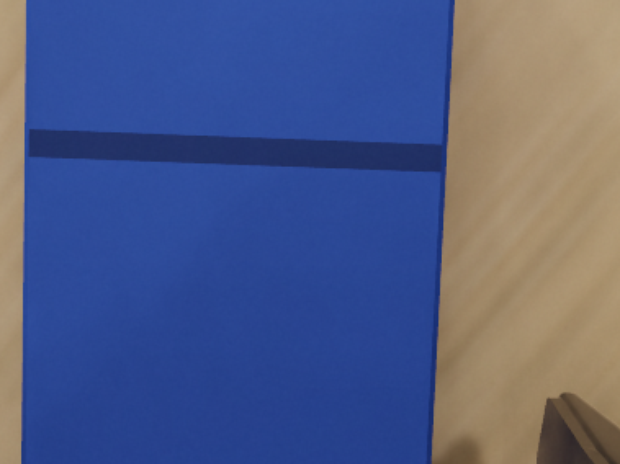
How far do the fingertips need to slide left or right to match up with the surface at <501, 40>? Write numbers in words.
right: one inch
